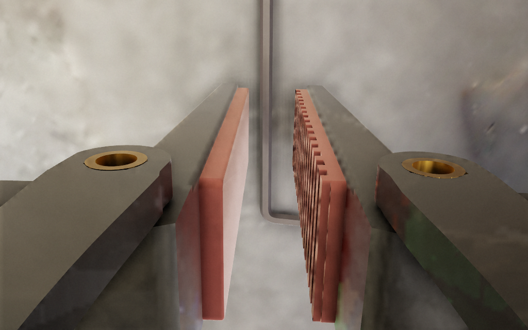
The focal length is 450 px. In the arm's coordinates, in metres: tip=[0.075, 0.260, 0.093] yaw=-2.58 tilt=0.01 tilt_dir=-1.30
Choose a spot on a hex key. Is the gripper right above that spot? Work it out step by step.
Hex key: at (263, 28)
Where the gripper would land: (271, 118)
Offset right in the picture ≈ -0.003 m
Offset up in the picture ≈ 0.025 m
Picture right, in the arm's axes = (cos(yaw), sin(yaw)) = (cos(-2.58), sin(-2.58)) = (-0.846, -0.533)
Picture up, in the arm's axes = (-sin(yaw), cos(yaw)) = (0.533, -0.846)
Move = offset right × picture right + offset up × picture up = -0.003 × (-0.846, -0.533) + 0.025 × (0.533, -0.846) = (0.016, -0.020) m
Goal = tip + move = (0.075, 0.260) + (0.016, -0.020) = (0.091, 0.240) m
Length of the move = √(0.016² + (-0.020)²) = 0.026 m
Lined up (within 0.02 m)? 0.026 ≥ 0.02, so no
